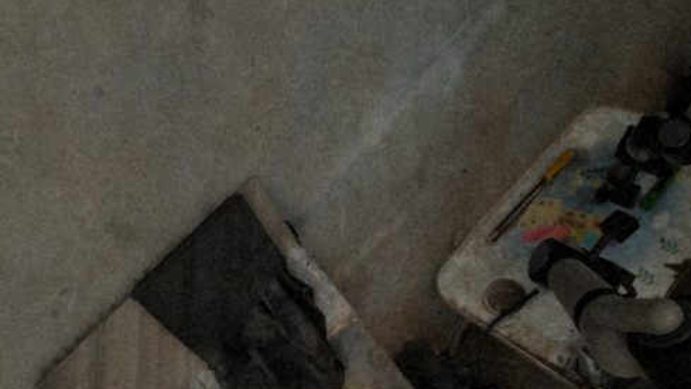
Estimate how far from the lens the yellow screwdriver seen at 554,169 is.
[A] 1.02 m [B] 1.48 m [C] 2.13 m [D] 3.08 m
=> [B]
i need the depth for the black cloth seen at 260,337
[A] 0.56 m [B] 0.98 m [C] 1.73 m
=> [B]
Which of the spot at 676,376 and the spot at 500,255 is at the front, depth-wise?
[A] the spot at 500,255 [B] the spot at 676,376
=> [B]
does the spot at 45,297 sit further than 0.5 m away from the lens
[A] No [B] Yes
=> [B]
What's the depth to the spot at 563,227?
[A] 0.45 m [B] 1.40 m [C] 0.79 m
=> [B]
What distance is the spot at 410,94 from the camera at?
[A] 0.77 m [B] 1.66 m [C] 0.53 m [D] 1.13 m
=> [D]
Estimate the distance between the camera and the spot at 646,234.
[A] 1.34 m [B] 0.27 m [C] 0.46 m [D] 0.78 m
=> [A]
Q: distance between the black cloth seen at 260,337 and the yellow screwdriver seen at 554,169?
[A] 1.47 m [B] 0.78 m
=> [B]
